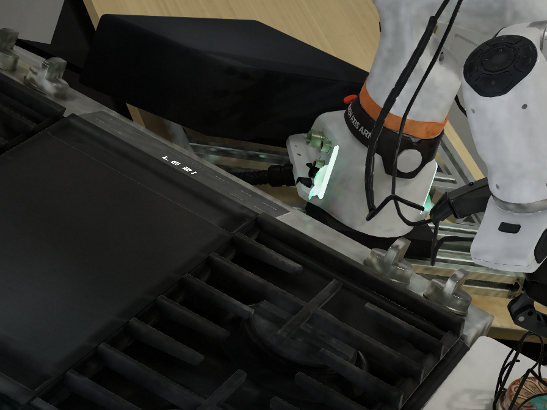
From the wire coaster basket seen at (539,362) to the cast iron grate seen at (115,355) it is 0.47 metres.
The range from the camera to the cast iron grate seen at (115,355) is 1.85 metres.
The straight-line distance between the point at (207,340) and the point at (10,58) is 0.48 metres.
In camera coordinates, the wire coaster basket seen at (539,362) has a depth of 2.07 metres.
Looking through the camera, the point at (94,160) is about 2.15 metres away.
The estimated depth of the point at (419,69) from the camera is 2.46 metres.
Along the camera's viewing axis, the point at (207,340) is 2.02 metres out.
